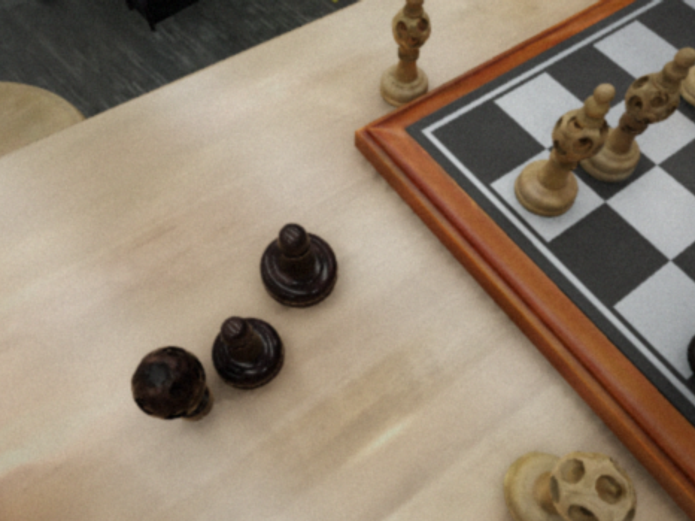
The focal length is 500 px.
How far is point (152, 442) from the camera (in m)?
0.205
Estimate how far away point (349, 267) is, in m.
0.245
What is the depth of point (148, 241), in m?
0.247
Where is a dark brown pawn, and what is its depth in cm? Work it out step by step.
Location: (294, 267)
Opposite edges: (268, 246), (329, 293)
Span in pixels = √((329 − 268)² + (293 − 246)²) = 77 px
Actual span ≈ 3.6 cm
Distance = focal length × actual span / span in pixels = 500 × 3.6 / 77 = 23.4 cm
